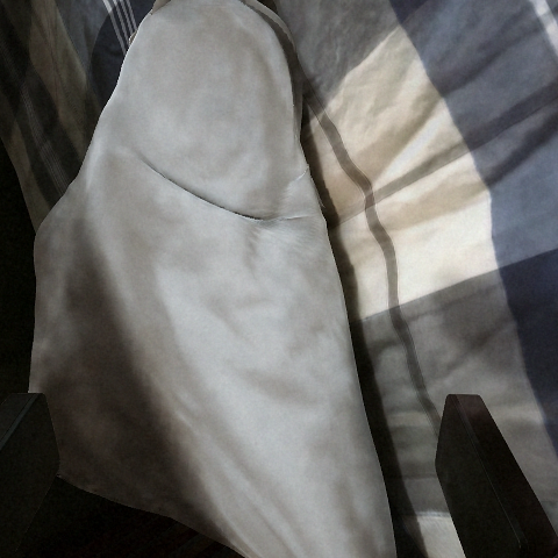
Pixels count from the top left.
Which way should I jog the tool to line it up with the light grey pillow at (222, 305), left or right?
left
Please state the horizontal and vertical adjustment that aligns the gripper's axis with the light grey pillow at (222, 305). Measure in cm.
left 3.2 centimeters / down 8.8 centimeters
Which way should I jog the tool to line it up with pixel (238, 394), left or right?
left
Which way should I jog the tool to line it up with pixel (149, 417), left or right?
left
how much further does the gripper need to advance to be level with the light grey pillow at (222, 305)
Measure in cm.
20.8 centimeters
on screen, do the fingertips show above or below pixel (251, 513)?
above
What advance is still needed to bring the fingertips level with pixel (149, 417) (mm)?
243 millimeters
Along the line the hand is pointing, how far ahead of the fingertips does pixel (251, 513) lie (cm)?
16.5 centimeters
